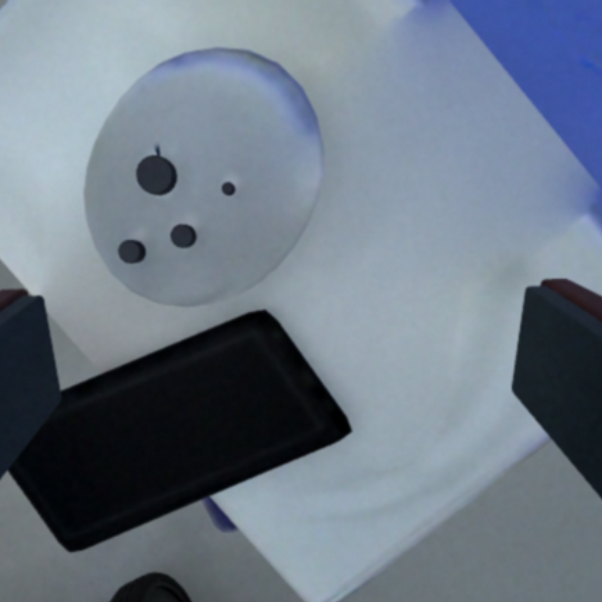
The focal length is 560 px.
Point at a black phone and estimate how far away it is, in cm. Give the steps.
Position in the image: (133, 430)
Endpoints: (22, 491), (311, 368)
Span in the image = sqrt((311 - 22)**2 + (491 - 368)**2) = 314 px
Real span ~ 13.7 cm
Depth = focal length * real span / span in the image = 560 * 13.7 / 314 = 24.4 cm
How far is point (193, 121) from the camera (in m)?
0.179
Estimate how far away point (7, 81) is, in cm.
23.0
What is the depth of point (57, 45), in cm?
22.7
